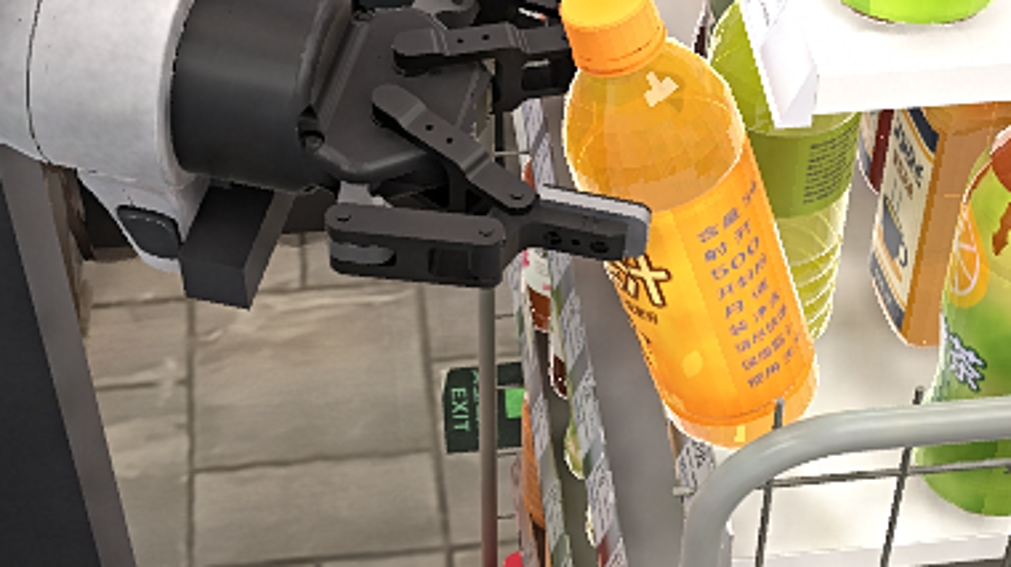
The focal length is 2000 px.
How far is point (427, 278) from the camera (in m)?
0.68
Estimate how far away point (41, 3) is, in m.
0.68
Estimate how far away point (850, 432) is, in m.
0.73
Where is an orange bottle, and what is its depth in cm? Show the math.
Pixel: (685, 302)
Edges: (612, 276), (773, 217)
Span in pixels = sqrt((773 - 612)^2 + (276 - 217)^2) = 171 px
True span: about 6.2 cm
Depth = focal length * true span / span in pixels = 2000 * 6.2 / 171 = 72.5 cm
